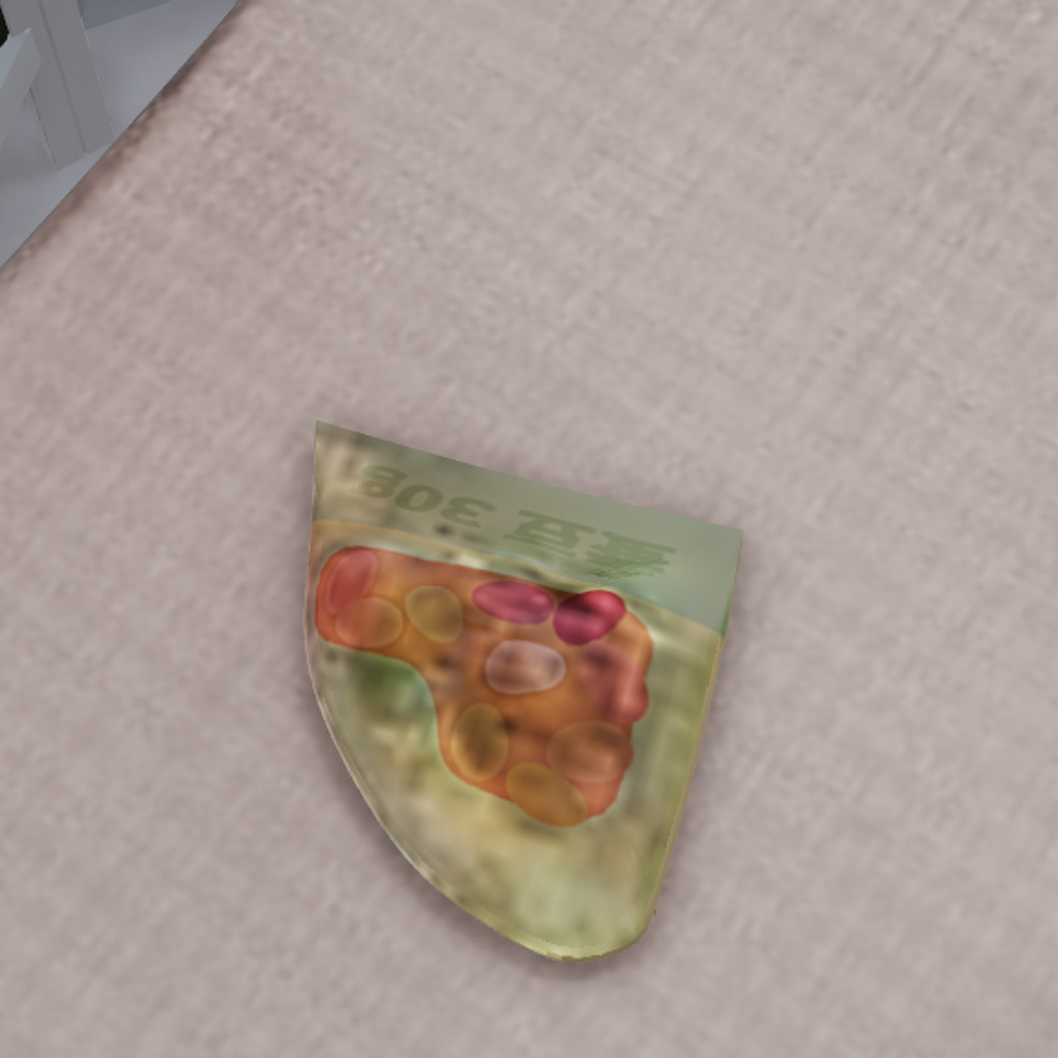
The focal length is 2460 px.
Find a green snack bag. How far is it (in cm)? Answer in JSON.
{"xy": [546, 803], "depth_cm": 47.7}
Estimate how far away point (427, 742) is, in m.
0.483
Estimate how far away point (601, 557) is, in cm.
50.5
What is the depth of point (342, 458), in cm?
51.9
